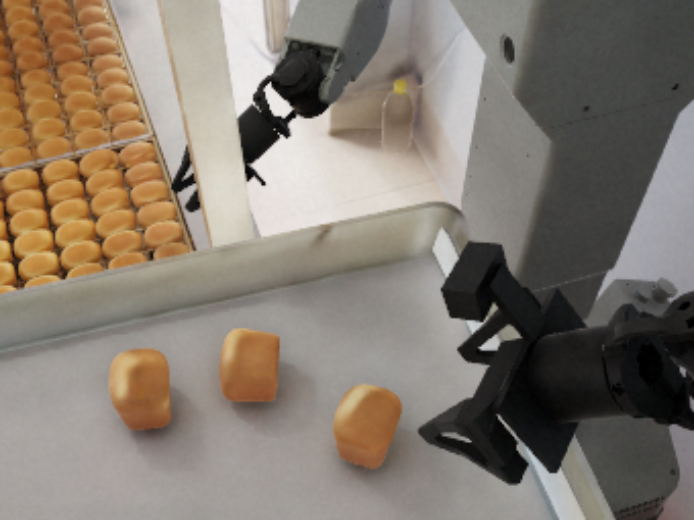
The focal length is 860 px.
### Distance from the golden loaf at pixel 370,412 to the white strip at pixel 558,494? In centimeters, please. No need to be exact. Say it as you would aloud.
sixteen centimetres

### what depth is the white strip at pixel 558,494 at
In centimeters, please. No need to be exact. Say it as you would aloud.
sixty-four centimetres

### Check whether the golden loaf at pixel 370,412 lies at a greater depth than the gridded baking mould at pixel 131,76.
nope

### Looking at this photo, what's the depth of pixel 641,111? In centimeters, please. No need to be exact. Say it as you would aloud.
ninety-six centimetres

### How far off is pixel 115,41 from whoever took this picture? In centimeters, please. No need to be exact. Say it as you would aloud.
one hundred sixty-nine centimetres

### Okay, pixel 525,227 versus pixel 266,337: which one's closer to the camera?
pixel 266,337

### As seen in the photo, which lies farther from the camera: pixel 466,264 or pixel 154,439?
pixel 154,439

### Depth estimate for pixel 574,486, please. In centimeters, please. No need to be exact. Say it as you would aloud.
sixty-three centimetres

